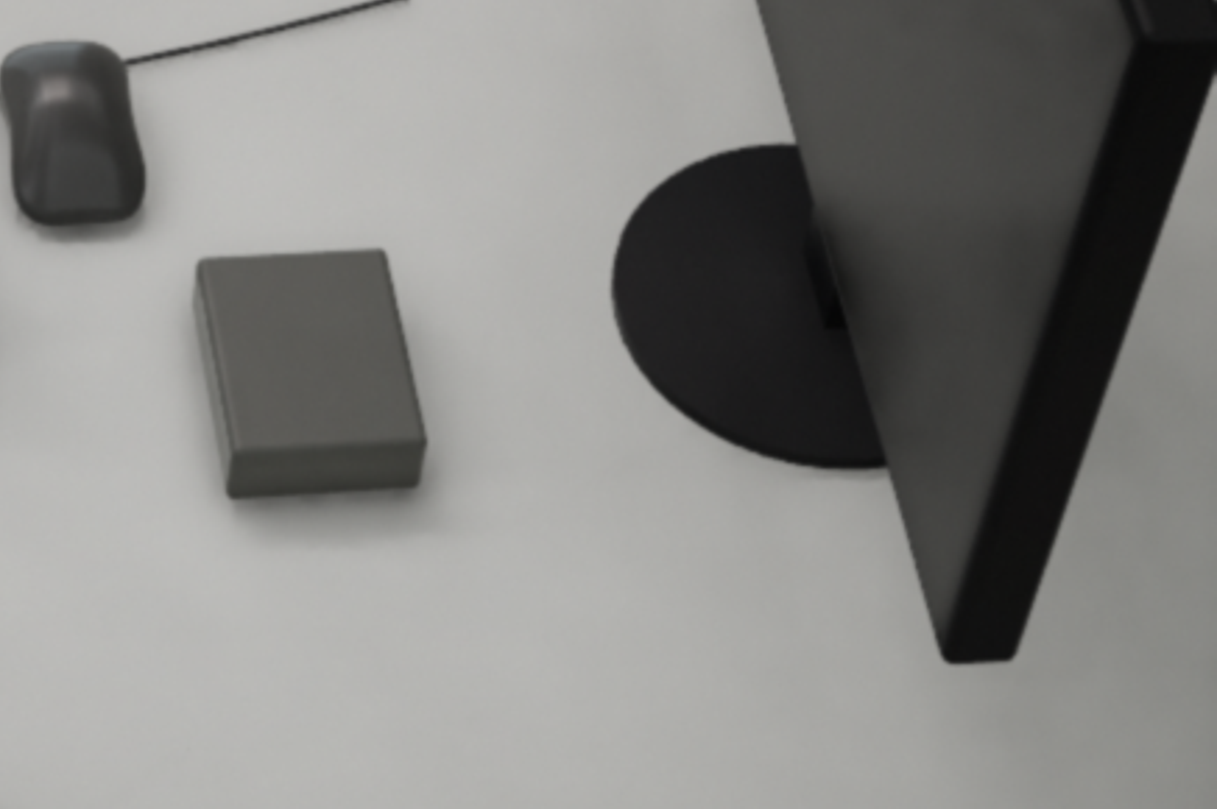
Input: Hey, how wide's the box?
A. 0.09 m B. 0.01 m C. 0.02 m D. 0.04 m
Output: A
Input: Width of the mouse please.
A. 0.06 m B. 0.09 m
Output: A
